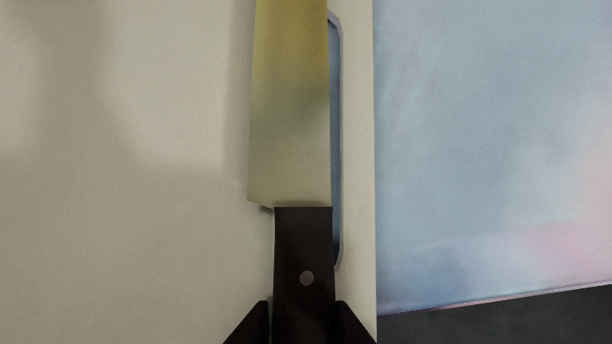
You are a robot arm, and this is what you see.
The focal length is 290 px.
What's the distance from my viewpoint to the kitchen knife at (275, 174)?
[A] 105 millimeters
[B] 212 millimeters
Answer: [A]
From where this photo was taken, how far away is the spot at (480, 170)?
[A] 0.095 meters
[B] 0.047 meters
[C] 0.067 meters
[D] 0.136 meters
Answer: [D]
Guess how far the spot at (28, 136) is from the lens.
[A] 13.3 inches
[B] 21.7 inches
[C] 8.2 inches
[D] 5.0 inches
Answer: [D]
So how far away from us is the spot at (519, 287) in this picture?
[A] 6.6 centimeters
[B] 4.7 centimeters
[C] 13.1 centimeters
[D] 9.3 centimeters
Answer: [C]
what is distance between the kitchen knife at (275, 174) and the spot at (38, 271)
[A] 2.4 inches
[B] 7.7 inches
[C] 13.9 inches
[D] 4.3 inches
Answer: [D]
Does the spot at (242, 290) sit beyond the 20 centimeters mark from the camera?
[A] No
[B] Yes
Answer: [A]
